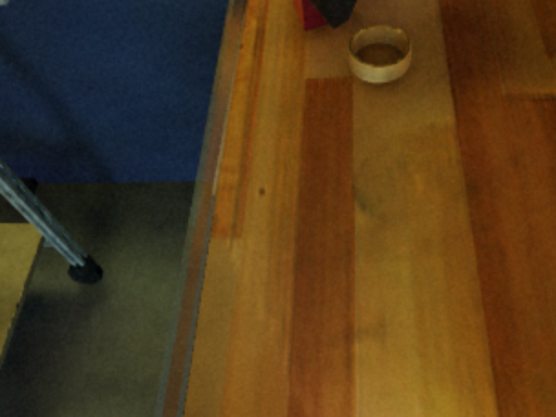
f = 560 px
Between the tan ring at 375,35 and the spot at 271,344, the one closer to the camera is the spot at 271,344.
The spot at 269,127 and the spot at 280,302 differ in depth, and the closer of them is the spot at 280,302.
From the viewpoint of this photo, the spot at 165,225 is ninety-five centimetres away.
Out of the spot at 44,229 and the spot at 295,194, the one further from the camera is the spot at 44,229.
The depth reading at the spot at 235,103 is thirty-six centimetres.
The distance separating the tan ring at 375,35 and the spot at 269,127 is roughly ten centimetres.
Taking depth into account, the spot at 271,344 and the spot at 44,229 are fifty-eight centimetres apart.
